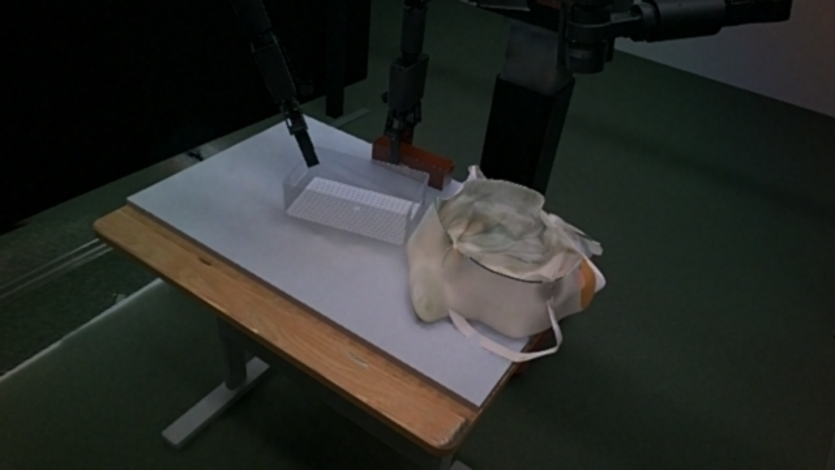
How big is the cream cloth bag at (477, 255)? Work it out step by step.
True size: about 29.5 cm
Edge pixels: (424, 216), (563, 318)
Apparent size = sqrt((563 - 424)^2 + (318 - 216)^2) = 172 px
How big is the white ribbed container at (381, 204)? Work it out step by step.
True size: about 27.0 cm
Edge pixels: (286, 177), (421, 211)
Apparent size = sqrt((421 - 286)^2 + (211 - 177)^2) = 139 px
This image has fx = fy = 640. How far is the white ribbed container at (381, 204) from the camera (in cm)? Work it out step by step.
Distance from the camera = focal length * true size / apparent size = 640 * 27.0 / 139 = 124.3 cm
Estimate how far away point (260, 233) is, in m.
1.202
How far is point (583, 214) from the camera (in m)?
2.523
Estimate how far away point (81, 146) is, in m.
2.220
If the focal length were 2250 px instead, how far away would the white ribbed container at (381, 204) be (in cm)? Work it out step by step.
Distance from the camera = focal length * true size / apparent size = 2250 * 27.0 / 139 = 437.1 cm
